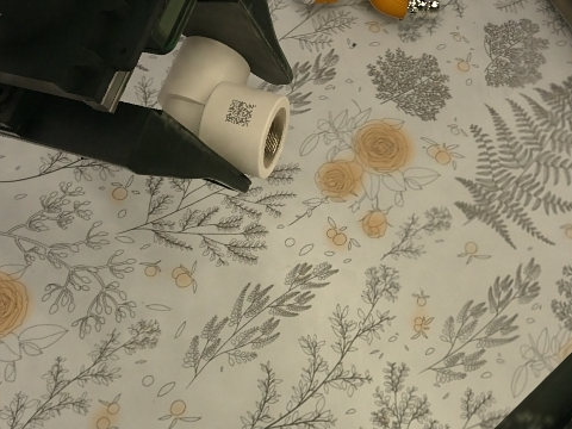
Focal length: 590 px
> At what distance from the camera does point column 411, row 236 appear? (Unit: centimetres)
38.8
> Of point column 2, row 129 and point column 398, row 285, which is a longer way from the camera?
point column 398, row 285
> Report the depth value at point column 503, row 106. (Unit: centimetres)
43.4
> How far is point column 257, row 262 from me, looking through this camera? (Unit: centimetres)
37.0
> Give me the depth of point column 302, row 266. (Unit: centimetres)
37.2
